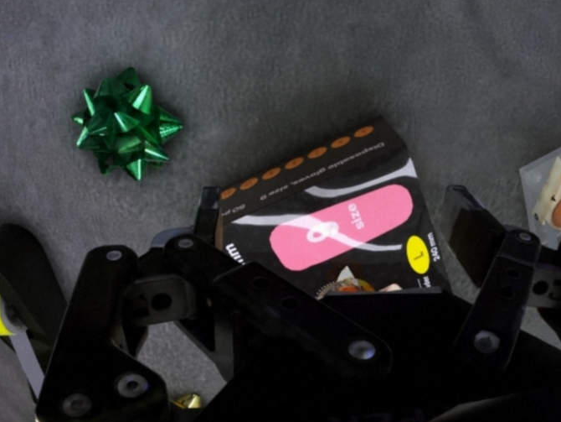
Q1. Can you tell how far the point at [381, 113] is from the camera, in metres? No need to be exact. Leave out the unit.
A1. 0.27

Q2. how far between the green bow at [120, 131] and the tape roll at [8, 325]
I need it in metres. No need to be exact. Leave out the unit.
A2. 0.17

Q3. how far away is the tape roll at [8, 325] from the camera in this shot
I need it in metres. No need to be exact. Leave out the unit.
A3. 0.27

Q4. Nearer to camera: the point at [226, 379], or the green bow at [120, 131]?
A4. point at [226, 379]

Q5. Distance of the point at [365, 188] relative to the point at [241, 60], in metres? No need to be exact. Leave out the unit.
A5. 0.11

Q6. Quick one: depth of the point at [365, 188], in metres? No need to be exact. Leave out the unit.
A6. 0.24

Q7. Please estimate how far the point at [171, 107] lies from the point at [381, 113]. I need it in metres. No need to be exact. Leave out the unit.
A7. 0.14

